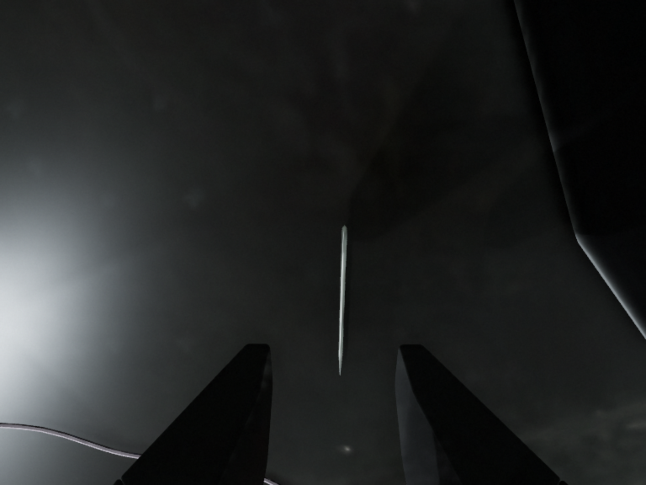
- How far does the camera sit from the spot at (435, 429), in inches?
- Around 2.8 inches.
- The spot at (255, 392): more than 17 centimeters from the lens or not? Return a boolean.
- False
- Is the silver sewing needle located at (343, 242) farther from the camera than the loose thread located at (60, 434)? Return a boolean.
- False
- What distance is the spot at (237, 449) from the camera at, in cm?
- 6.9 centimeters.
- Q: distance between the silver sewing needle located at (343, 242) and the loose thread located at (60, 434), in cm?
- Around 8.9 centimeters.
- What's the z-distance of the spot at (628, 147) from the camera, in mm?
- It's roughly 87 millimeters from the lens.
